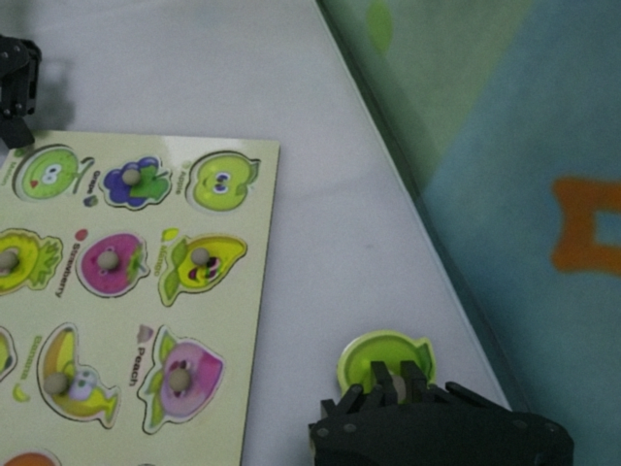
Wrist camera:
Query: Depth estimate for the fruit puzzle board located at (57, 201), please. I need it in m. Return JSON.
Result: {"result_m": 0.261}
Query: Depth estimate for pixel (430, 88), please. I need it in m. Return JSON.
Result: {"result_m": 0.241}
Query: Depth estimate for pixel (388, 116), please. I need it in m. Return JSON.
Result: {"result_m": 0.313}
